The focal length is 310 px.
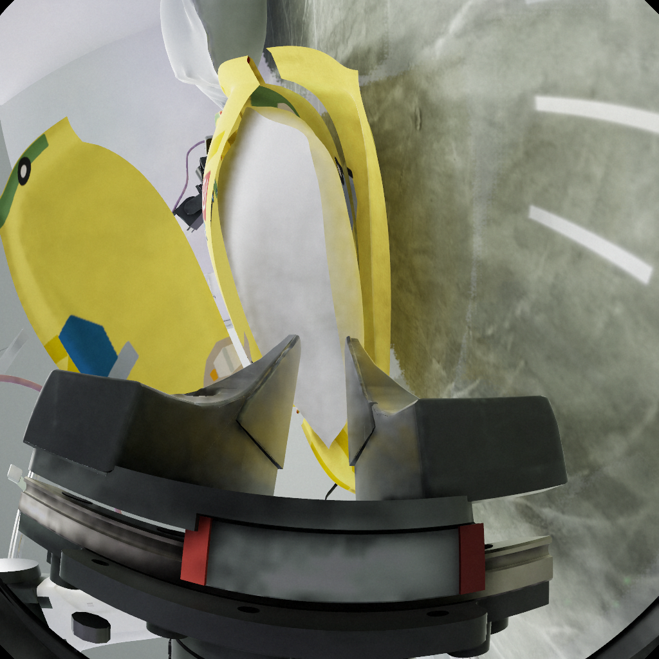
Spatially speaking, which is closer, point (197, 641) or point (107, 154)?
point (197, 641)

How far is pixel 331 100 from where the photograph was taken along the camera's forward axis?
0.12 meters

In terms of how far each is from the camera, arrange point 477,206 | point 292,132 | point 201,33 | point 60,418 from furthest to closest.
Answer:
1. point 201,33
2. point 292,132
3. point 477,206
4. point 60,418

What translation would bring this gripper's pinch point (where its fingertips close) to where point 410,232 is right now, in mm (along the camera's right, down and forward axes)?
(40, -45, -9)

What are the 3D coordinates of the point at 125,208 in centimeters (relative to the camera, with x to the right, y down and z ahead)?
(-10.2, -6.1, 12.6)

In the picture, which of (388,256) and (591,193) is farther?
(388,256)

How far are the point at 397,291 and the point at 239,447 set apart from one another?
0.12 m

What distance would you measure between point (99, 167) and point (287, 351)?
0.12m

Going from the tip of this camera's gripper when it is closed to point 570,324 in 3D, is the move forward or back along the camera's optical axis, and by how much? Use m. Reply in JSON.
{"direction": "back", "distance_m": 0.083}

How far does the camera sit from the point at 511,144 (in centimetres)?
6.0

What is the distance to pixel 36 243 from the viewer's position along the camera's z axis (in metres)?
0.09

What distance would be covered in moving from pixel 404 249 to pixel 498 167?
0.256 ft

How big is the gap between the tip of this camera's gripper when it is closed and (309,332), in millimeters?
26

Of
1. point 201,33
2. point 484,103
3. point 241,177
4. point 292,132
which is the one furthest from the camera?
point 201,33

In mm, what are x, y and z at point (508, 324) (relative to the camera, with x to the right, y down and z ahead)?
(54, -2, 84)

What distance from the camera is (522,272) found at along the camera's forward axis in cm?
7.3

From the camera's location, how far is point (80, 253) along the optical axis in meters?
0.11

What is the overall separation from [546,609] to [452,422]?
12.6 cm

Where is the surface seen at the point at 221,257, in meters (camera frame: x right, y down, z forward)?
(-0.099, -0.066, 0.273)

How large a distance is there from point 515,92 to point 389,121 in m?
0.08

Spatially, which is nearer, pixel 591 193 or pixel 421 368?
pixel 591 193

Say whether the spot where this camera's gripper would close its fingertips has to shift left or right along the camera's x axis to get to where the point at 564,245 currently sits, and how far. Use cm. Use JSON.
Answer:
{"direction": "right", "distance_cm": 5.7}

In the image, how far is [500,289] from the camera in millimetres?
84

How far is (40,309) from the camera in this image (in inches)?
3.76

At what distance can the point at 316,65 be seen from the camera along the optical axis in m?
0.09

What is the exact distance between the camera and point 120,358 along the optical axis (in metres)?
0.15

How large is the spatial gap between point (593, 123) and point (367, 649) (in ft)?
0.28
